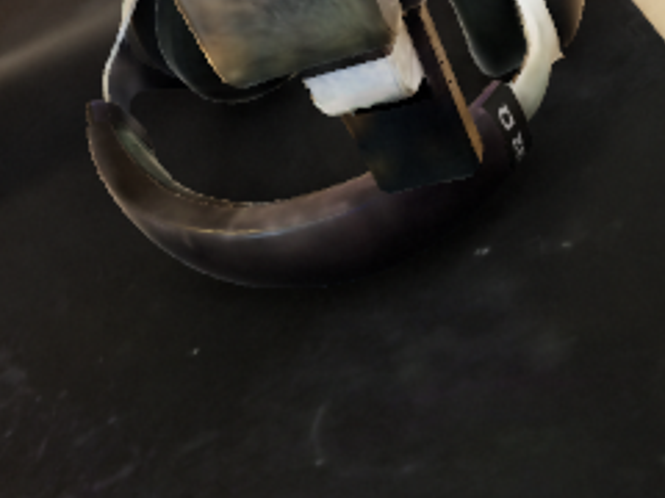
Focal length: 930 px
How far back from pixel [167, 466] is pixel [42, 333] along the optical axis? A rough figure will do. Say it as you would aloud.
Nine centimetres

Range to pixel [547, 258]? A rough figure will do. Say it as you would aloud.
Thirty-two centimetres

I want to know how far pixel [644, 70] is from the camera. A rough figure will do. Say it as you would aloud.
Thirty-six centimetres

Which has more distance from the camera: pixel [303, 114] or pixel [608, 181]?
Pixel [303, 114]

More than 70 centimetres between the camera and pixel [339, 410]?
No

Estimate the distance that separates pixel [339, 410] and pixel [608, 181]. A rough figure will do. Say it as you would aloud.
Thirteen centimetres

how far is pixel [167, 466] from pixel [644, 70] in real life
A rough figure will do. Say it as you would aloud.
Twenty-four centimetres

